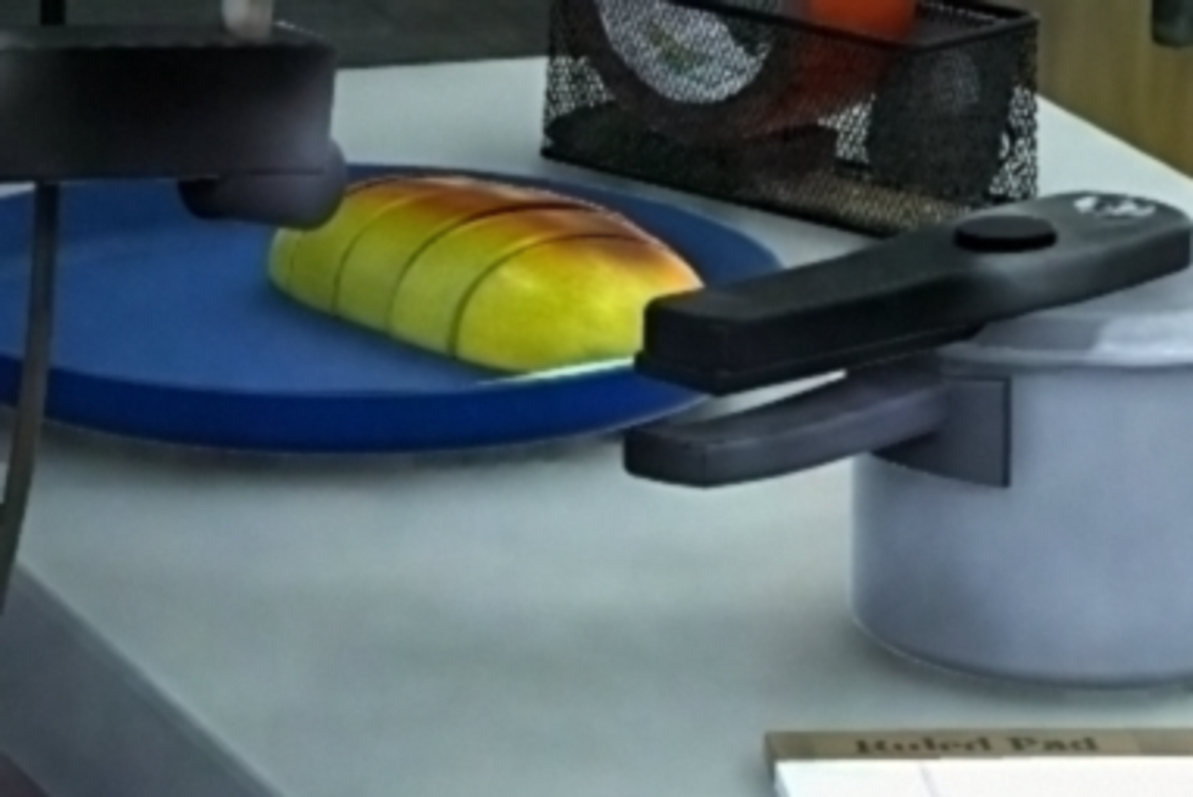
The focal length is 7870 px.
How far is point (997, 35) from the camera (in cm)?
232.1
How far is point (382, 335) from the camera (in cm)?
217.9
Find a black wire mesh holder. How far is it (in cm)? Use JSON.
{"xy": [916, 51], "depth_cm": 229.5}
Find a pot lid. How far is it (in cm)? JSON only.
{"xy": [1022, 279], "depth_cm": 188.1}
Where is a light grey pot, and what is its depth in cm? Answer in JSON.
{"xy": [1032, 476], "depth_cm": 188.8}
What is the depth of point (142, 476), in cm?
205.2
